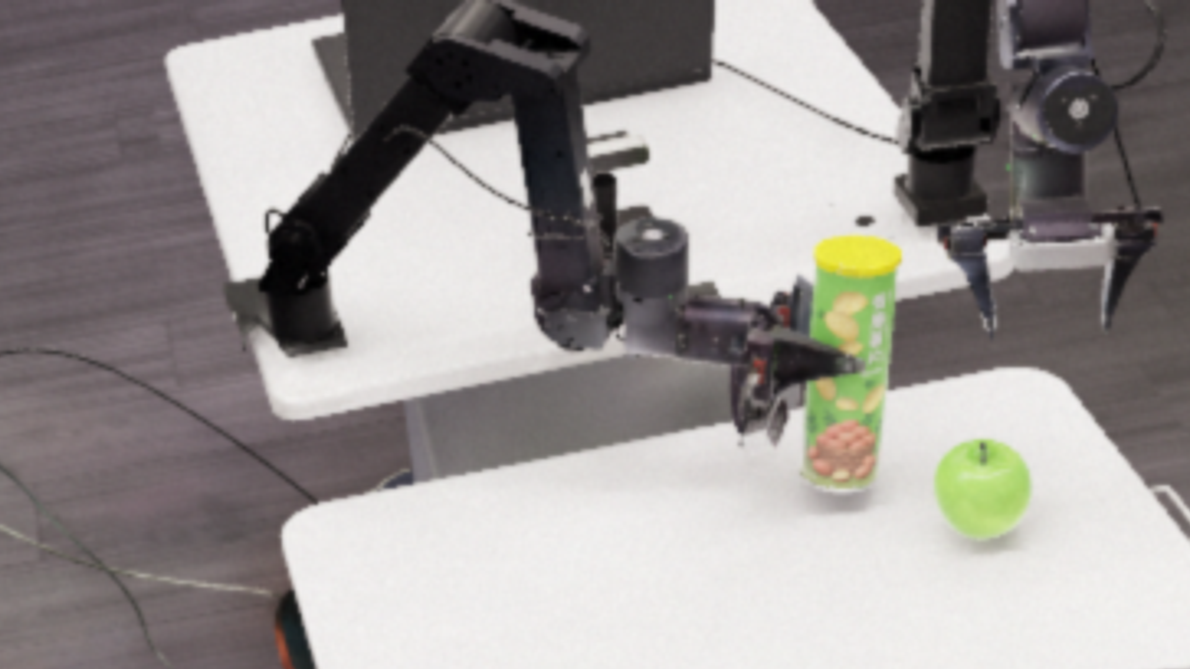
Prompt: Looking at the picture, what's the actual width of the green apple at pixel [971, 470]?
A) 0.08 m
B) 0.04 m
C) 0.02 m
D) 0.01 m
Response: A)

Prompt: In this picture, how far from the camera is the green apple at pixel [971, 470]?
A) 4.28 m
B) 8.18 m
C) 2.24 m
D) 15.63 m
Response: C)

